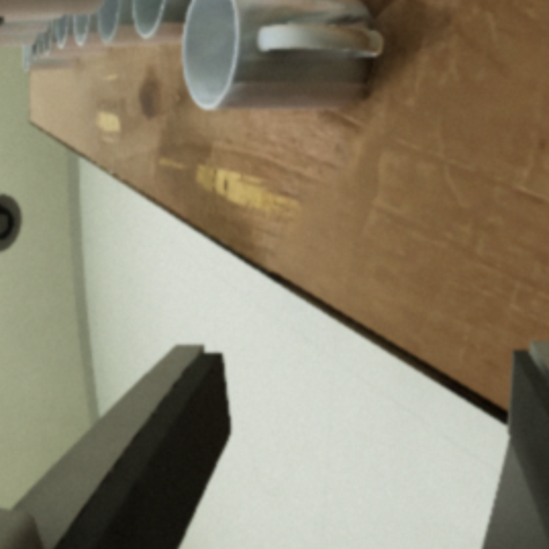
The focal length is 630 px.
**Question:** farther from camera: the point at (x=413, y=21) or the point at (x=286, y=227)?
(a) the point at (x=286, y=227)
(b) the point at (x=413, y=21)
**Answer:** a

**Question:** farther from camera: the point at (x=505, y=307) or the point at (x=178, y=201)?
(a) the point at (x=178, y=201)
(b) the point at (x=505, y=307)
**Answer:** a

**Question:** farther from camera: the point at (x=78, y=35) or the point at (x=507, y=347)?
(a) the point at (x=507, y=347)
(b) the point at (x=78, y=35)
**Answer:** b

